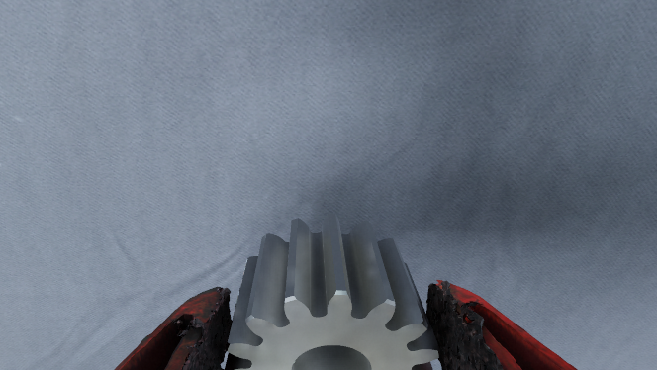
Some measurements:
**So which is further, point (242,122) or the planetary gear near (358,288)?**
Point (242,122)

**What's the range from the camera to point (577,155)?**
About 132 mm

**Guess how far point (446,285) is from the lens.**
About 71 mm

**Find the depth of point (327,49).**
About 108 mm

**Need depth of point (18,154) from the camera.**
About 116 mm

